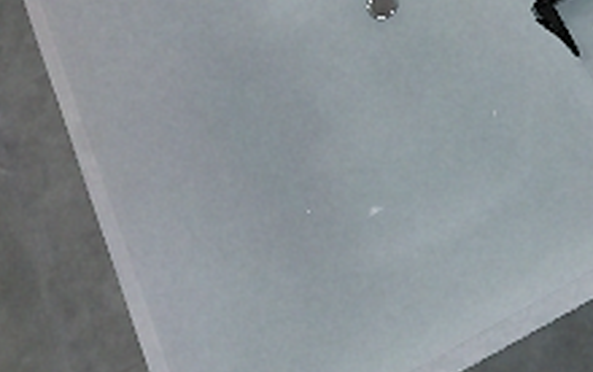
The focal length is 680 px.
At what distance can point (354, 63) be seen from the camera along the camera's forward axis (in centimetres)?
144.3

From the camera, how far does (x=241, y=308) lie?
111.4cm

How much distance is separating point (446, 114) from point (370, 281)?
36.7 centimetres

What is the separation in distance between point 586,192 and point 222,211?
0.610m

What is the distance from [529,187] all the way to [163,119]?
648 millimetres

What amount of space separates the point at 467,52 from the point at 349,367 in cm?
67.2

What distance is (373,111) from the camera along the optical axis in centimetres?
140.1

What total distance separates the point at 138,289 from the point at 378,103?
2.119 ft

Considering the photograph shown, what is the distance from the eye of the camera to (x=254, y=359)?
106.7 cm

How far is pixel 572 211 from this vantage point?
3.283 feet

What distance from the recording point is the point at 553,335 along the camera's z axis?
1.256m

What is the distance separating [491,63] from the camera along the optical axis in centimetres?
126.9

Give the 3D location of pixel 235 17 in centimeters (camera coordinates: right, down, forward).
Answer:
(-13.0, -38.3, 157.9)

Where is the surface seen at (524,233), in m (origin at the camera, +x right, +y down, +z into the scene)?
(0.361, 0.076, 1.045)

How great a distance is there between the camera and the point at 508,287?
35.62 inches

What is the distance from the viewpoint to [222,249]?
1.163m

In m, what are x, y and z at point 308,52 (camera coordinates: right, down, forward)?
(0.031, -0.291, 1.492)
